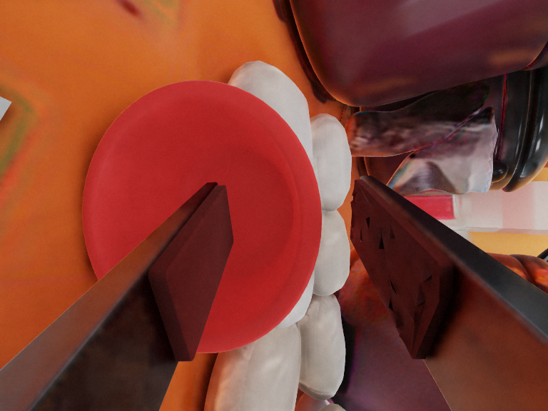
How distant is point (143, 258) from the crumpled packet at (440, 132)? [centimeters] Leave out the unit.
32.6
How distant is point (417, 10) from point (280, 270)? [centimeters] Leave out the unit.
20.3
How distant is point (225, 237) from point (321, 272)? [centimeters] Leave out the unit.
13.3
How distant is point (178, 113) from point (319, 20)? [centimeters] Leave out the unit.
16.7
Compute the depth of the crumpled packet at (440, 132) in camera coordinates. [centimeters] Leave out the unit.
26.8
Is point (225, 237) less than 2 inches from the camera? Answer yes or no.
no
